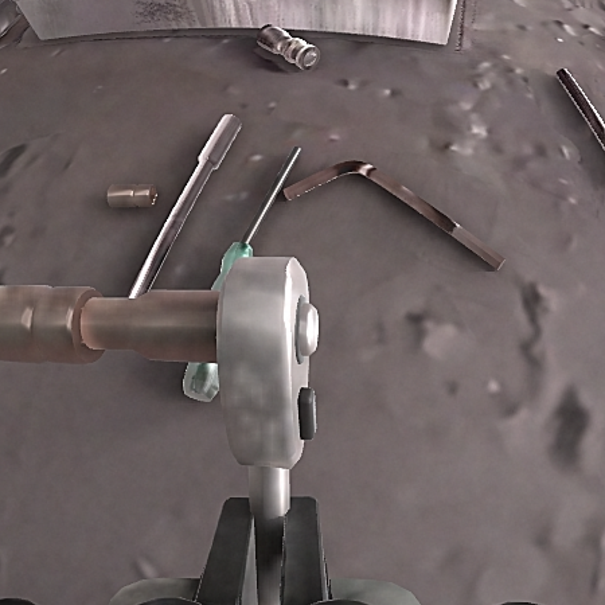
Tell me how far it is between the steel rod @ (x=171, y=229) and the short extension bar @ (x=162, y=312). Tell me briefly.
Approximately 17.6 cm.
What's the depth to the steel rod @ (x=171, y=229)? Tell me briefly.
24.5 cm.
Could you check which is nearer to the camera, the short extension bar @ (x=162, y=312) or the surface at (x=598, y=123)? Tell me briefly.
Going with the short extension bar @ (x=162, y=312).
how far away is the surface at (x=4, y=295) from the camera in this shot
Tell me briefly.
That's 8.5 cm.
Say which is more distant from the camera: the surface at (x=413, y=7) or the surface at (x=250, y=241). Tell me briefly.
The surface at (x=413, y=7) lies farther out.
